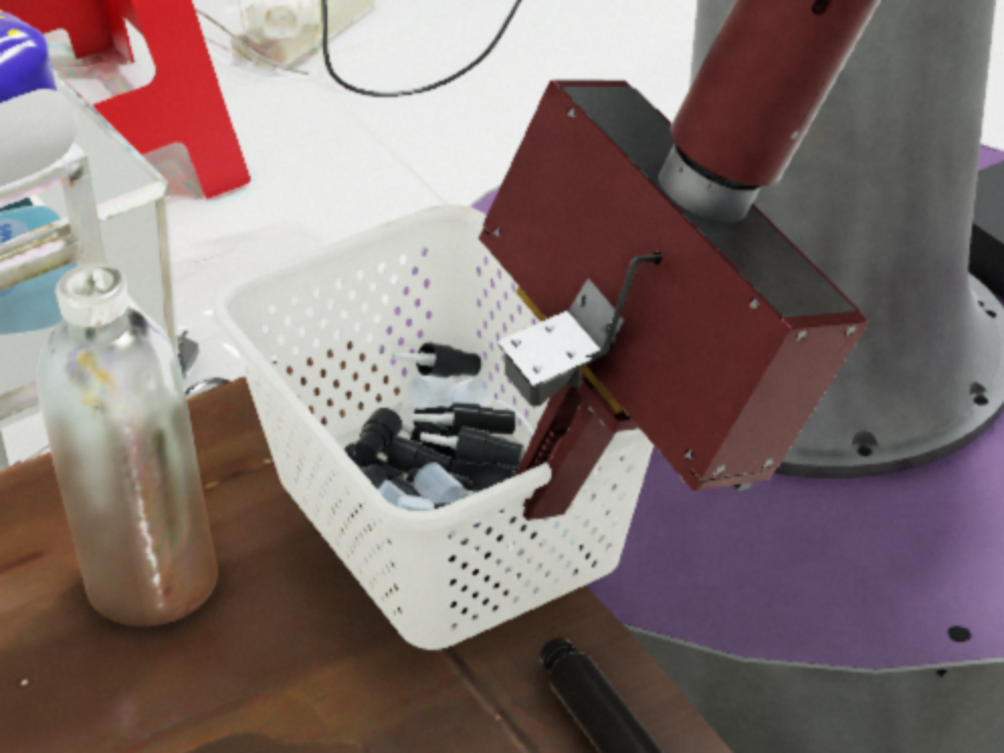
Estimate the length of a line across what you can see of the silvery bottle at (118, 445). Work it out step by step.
Actual size ≈ 6.7 cm
Edge pixels: (52, 458), (191, 431)
Size in the image = √((191 − 52)² + (458 − 431)²) = 142 px
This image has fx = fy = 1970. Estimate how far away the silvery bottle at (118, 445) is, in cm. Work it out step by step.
Depth = focal length × actual size / size in the image = 1970 × 6.7 / 142 = 93.0 cm
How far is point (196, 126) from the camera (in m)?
1.962
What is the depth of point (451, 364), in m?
1.012
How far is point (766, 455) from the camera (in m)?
0.768
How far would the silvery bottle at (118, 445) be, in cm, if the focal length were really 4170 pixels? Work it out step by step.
Depth = focal length × actual size / size in the image = 4170 × 6.7 / 142 = 196.8 cm
